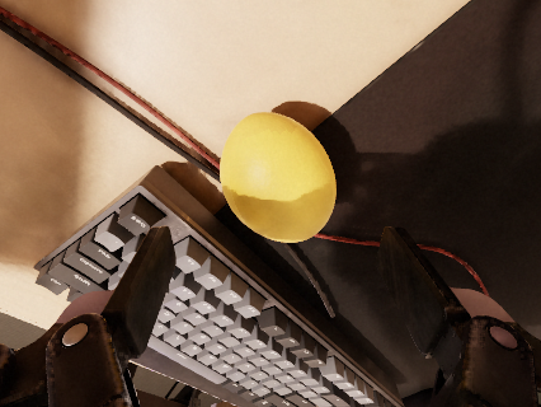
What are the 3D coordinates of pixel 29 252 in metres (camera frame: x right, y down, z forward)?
(-0.192, 0.035, 0.199)

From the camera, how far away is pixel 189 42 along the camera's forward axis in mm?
116

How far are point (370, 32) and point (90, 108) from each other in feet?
0.518

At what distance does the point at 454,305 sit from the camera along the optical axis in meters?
0.074

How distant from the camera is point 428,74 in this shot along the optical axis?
0.127m

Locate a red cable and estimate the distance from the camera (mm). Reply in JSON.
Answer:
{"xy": [123, 89], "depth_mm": 125}

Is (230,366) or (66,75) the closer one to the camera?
(66,75)

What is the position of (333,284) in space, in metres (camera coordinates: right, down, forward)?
(0.052, 0.063, 0.227)

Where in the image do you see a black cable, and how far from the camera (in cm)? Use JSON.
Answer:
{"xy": [132, 117], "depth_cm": 13.3}

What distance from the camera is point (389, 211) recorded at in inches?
7.16

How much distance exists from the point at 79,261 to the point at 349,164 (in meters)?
0.182

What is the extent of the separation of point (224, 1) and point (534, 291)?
1.081 feet

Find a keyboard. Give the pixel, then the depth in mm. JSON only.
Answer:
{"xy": [243, 324], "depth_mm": 197}

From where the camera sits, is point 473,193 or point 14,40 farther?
point 473,193

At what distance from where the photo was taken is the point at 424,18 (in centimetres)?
11.4

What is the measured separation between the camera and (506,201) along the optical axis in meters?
0.180

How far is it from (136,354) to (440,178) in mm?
184

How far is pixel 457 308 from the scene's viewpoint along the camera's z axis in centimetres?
7.4

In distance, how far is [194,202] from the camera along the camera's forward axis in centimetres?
16.2

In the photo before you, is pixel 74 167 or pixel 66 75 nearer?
pixel 66 75
